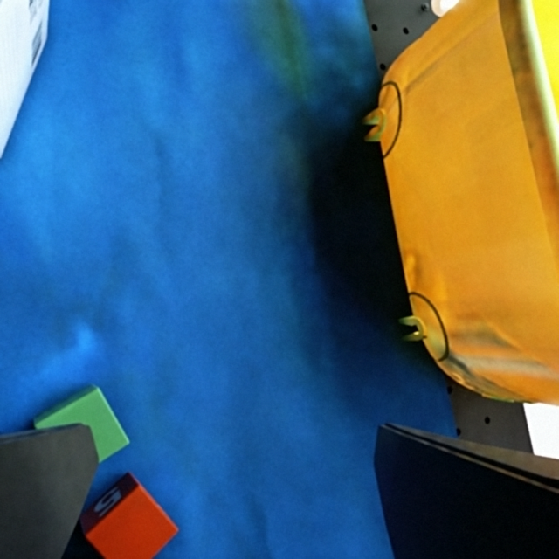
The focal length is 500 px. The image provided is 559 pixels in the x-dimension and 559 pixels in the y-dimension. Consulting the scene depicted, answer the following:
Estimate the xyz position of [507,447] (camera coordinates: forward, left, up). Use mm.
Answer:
(375, -171, -126)

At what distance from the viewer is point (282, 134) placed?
0.32m

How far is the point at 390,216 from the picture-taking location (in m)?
0.35

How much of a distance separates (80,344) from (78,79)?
142 mm

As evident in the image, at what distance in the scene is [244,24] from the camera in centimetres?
31.9

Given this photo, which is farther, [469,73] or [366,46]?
[366,46]

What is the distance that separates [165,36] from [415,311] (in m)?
0.23

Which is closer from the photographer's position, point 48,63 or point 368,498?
point 48,63

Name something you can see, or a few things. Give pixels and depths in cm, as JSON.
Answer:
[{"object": "red cube", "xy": [115, 535], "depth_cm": 22.1}]

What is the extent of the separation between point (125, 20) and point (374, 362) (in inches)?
10.05

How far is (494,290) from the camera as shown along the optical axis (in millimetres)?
262

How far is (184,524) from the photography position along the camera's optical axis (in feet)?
0.86

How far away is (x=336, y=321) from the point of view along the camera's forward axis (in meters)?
0.32

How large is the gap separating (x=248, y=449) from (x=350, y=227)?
0.510 ft

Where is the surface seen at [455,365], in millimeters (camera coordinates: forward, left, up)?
(313, -110, -54)

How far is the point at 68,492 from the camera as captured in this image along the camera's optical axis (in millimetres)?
93

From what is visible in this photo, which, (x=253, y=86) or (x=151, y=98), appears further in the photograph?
(x=253, y=86)

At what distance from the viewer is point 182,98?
0.29 metres
